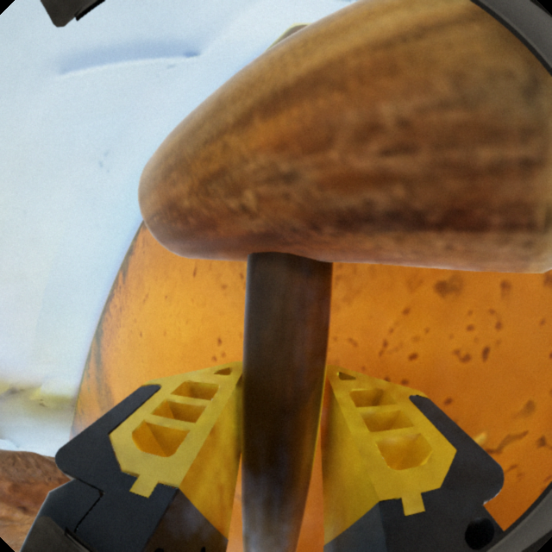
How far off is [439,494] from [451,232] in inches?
1.60

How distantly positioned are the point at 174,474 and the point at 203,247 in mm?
64

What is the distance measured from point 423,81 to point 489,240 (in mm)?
22

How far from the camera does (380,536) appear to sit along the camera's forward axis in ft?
0.072

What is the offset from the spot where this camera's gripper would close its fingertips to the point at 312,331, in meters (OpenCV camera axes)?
(0.006, -0.022, -0.027)

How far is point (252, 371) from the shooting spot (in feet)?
0.228

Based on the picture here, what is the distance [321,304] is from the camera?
0.215ft

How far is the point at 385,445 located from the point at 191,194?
0.241 ft

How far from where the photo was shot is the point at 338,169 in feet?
0.112

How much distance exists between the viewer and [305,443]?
0.066 meters

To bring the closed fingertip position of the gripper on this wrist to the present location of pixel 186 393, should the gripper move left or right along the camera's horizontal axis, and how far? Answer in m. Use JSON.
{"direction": "left", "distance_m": 0.029}

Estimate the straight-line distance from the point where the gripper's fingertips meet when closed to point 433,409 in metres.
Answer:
0.054

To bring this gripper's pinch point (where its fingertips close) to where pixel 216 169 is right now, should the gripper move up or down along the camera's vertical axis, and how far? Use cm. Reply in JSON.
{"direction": "up", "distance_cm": 5.8}

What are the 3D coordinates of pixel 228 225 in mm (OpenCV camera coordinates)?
(-11, -12, 62)

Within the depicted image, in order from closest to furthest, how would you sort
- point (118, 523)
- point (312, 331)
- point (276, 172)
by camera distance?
point (118, 523) → point (276, 172) → point (312, 331)

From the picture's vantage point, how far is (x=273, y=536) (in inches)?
2.54

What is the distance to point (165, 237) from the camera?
9.2 cm

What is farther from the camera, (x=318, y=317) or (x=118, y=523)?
(x=318, y=317)

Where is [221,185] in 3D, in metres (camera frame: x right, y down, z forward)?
(-0.012, -0.019, 0.052)

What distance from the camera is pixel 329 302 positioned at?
69 millimetres

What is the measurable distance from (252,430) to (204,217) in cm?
6.3

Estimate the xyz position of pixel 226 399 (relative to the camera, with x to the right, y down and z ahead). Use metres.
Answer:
(-0.012, 0.031, 0.060)

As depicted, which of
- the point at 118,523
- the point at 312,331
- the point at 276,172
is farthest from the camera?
the point at 312,331

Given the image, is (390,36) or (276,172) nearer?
(390,36)

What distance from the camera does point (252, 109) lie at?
0.121 ft

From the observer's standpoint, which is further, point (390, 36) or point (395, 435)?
point (395, 435)
